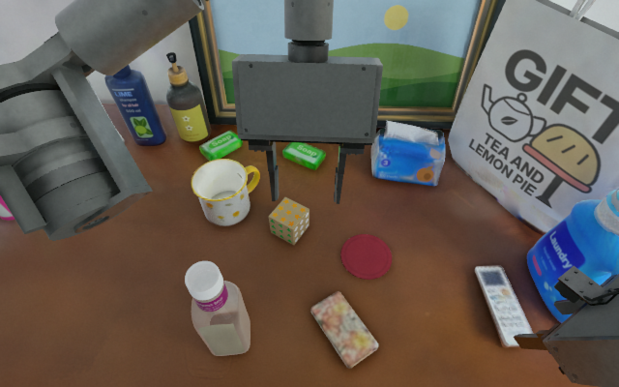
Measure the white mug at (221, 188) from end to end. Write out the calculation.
Real size ≈ 12.3 cm
Edge pixels: (210, 222), (231, 159)
Size in pixels = √((231 - 210)² + (222 - 159)²) = 66 px
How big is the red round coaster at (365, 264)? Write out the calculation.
Real size ≈ 9.1 cm
Edge pixels: (340, 256), (391, 256)
Size in pixels = 391 - 340 = 51 px
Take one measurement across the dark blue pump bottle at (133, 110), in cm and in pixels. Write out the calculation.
Real size ≈ 7.1 cm
Edge pixels: (121, 115), (153, 102)
Size in pixels = √((153 - 121)² + (115 - 102)²) = 35 px
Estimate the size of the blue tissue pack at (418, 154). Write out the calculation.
Real size ≈ 14.4 cm
Edge pixels: (371, 148), (444, 158)
Size in pixels = √((444 - 371)² + (158 - 148)²) = 74 px
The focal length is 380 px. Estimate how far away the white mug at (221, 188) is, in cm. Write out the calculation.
Distance = focal length × real size / size in pixels = 380 × 12.3 / 66 = 70.8 cm
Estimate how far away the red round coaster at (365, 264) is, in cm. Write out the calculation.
Distance = focal length × real size / size in pixels = 380 × 9.1 / 51 = 67.8 cm
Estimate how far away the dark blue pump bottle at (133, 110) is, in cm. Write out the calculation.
Distance = focal length × real size / size in pixels = 380 × 7.1 / 35 = 77.1 cm
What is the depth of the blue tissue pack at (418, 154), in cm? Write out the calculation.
Distance = focal length × real size / size in pixels = 380 × 14.4 / 74 = 73.9 cm
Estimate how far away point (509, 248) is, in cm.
68.0
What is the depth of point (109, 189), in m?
0.33
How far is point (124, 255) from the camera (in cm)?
67.1
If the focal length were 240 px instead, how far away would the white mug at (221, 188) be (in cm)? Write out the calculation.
Distance = focal length × real size / size in pixels = 240 × 12.3 / 66 = 44.7 cm
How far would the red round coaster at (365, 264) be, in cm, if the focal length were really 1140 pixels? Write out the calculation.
Distance = focal length × real size / size in pixels = 1140 × 9.1 / 51 = 203.4 cm
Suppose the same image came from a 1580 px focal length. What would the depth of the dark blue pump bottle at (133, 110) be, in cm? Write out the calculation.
Distance = focal length × real size / size in pixels = 1580 × 7.1 / 35 = 320.5 cm
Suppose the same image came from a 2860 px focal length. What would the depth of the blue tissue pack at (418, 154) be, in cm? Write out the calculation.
Distance = focal length × real size / size in pixels = 2860 × 14.4 / 74 = 556.5 cm
